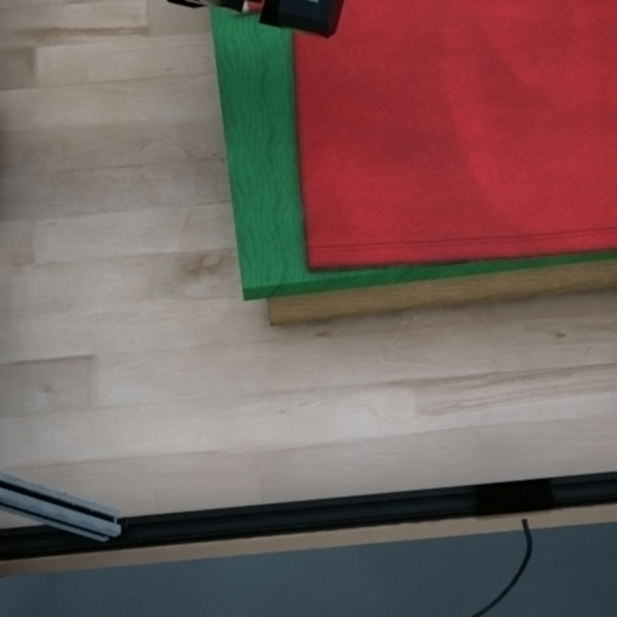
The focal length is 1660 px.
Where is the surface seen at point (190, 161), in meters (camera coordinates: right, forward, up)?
(-0.104, 1.470, 0.130)

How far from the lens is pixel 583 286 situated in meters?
1.392

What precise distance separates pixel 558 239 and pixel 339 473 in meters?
0.253

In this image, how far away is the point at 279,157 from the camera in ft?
4.415

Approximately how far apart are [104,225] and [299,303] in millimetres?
200

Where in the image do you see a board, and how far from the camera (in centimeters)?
[239,62], 139.3 centimeters

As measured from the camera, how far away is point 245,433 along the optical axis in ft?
4.398

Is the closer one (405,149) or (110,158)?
(405,149)

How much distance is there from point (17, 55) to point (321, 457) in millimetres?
492

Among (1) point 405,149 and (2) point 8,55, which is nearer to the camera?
(1) point 405,149

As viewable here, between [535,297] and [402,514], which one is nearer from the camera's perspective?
[402,514]

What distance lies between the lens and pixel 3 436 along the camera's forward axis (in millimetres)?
1343

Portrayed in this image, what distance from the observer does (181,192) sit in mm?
1455

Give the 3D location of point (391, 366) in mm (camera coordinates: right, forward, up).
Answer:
(69, 1367, -48)

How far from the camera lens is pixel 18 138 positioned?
148.6cm

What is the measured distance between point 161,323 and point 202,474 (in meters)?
0.143

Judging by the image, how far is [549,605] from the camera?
2.044 metres

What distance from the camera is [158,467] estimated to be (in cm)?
132.7
